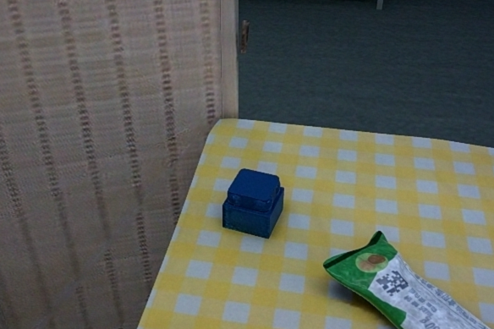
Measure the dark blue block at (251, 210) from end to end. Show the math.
Actual span ≈ 8.1 cm
Opposite edges: (246, 233), (261, 172)
Span in the image = √((261 - 246)² + (233 - 172)²) = 63 px
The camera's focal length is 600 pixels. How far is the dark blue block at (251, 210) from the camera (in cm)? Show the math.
Distance = focal length · actual span / span in the image = 600 · 8.1 / 63 = 77.1 cm
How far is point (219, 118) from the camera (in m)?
1.016
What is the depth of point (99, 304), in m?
1.214
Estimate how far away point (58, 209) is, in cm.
106.4
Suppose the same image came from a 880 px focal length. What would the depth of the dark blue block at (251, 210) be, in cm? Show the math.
Distance = focal length · actual span / span in the image = 880 · 8.1 / 63 = 113.1 cm
